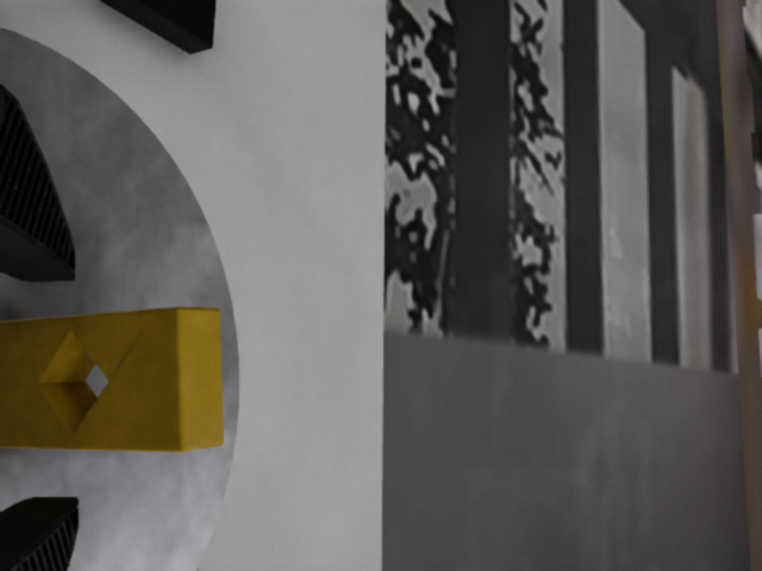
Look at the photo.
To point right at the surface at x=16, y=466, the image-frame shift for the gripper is down.
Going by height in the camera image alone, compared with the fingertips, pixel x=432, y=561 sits lower.
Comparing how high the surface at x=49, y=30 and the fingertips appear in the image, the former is higher.
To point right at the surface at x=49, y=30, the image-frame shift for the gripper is up.
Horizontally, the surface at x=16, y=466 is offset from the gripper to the left.
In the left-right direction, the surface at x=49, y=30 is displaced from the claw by 4.4 inches to the left.
